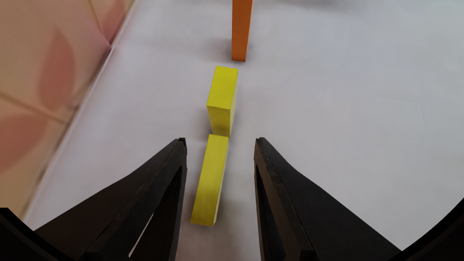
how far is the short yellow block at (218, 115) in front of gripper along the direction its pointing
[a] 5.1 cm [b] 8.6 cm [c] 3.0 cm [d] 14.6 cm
[c] 3.0 cm
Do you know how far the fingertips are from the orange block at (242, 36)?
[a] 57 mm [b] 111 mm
[b] 111 mm
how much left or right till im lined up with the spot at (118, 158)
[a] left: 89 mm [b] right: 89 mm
[a] left: 89 mm
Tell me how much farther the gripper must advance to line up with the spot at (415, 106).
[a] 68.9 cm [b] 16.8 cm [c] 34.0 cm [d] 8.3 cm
[d] 8.3 cm
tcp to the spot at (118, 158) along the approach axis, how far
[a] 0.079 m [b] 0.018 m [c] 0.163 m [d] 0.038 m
[d] 0.038 m
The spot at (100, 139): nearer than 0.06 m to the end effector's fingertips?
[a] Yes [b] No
[b] No
